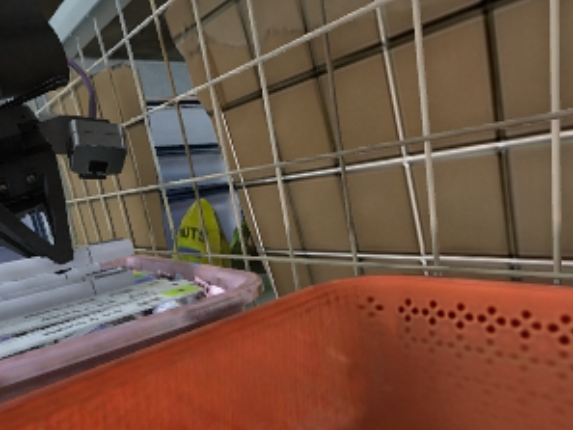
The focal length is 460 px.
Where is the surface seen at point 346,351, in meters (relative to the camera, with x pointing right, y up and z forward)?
(0.035, -0.080, 0.254)

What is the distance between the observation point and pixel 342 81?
323 mm

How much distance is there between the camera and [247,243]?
536 millimetres

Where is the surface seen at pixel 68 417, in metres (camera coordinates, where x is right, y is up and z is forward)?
(-0.081, -0.077, 0.168)

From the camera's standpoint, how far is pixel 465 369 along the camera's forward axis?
8.42 inches

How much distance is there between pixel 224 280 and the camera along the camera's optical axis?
0.36 meters

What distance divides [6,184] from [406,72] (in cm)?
28.0

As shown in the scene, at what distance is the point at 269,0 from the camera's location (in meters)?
0.35

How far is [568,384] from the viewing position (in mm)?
178

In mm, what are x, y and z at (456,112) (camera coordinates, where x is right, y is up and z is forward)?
(95, 53, 267)

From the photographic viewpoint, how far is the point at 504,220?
0.26 meters

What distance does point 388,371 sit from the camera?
24.9cm

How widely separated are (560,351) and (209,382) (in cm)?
15.3

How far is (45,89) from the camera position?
43.1cm
